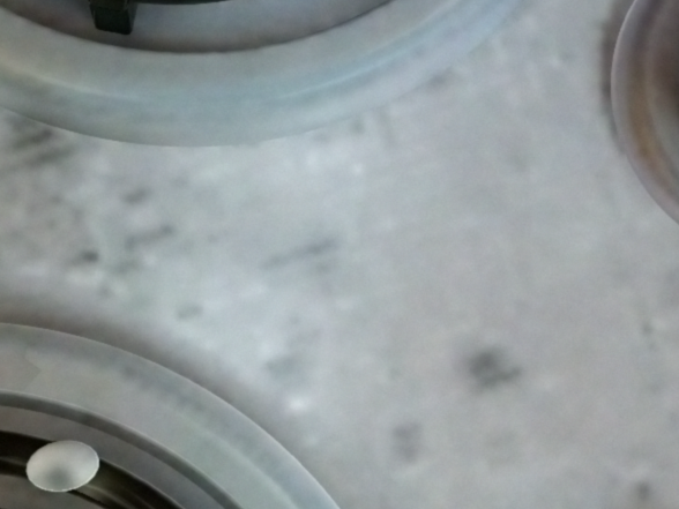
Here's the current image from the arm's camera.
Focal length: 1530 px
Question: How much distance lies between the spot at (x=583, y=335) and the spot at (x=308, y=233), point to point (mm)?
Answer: 44 mm

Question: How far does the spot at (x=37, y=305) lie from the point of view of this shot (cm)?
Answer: I'd estimate 22.4 cm.

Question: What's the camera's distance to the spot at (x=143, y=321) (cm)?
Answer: It's roughly 22.5 cm from the lens.

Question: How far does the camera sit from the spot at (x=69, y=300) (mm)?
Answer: 224 mm or so.

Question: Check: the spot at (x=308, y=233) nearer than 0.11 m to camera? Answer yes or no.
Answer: no

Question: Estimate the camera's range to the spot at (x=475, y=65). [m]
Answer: 0.235 m from the camera.

